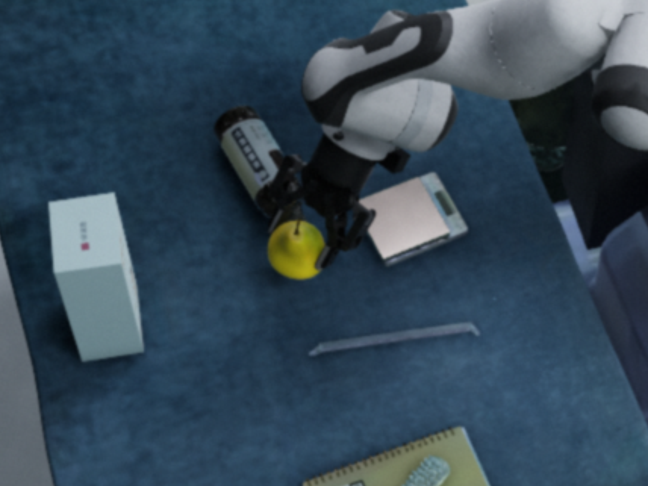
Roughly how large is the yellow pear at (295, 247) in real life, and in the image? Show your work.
Physical span ≈ 7.4 cm
Edges: (289, 277), (301, 221)
Apparent span = sqrt((301 - 289)^2 + (277 - 221)^2) = 57 px
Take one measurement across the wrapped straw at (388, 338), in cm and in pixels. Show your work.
Physical span ≈ 20.7 cm
Edges: (316, 347), (476, 328)
Apparent span = sqrt((476 - 316)^2 + (347 - 328)^2) = 161 px
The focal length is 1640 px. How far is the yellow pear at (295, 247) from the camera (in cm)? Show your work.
Distance from the camera = focal length * physical span / apparent span = 1640 * 7.4 / 57 = 212.9 cm
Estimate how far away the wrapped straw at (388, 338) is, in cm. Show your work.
Distance from the camera = focal length * physical span / apparent span = 1640 * 20.7 / 161 = 210.9 cm
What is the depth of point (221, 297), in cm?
213.1
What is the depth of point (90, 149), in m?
2.25
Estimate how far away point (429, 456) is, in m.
2.00
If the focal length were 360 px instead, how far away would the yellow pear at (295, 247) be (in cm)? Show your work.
Distance from the camera = focal length * physical span / apparent span = 360 * 7.4 / 57 = 46.7 cm
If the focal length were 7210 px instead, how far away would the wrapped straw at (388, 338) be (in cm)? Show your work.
Distance from the camera = focal length * physical span / apparent span = 7210 * 20.7 / 161 = 927.0 cm
